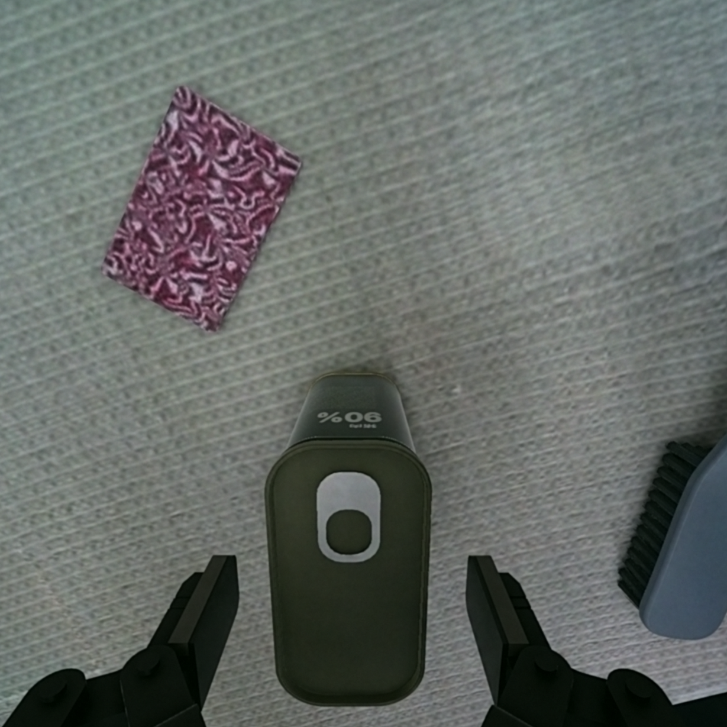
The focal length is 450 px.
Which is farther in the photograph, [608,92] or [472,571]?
[608,92]

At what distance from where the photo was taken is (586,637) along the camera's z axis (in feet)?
0.850

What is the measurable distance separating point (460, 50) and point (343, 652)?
0.236 meters

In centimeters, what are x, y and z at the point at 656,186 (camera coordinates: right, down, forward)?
(13.0, -7.8, 20.0)

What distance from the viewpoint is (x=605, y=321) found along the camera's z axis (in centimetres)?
21.5

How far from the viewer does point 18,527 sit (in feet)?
0.789

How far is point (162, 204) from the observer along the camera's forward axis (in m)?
0.199

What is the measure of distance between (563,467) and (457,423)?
62 millimetres

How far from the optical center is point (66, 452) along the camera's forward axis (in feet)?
0.755

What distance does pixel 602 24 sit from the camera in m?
0.185

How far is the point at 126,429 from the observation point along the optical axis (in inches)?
8.94

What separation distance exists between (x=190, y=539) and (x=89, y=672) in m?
0.114

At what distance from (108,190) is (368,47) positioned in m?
0.128

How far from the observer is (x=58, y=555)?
9.63 inches

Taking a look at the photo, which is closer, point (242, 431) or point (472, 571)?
point (472, 571)

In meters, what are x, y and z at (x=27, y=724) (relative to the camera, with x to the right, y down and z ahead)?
(-0.069, 0.074, 0.091)

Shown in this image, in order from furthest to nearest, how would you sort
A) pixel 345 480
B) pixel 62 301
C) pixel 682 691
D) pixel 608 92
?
pixel 682 691 > pixel 62 301 > pixel 608 92 > pixel 345 480
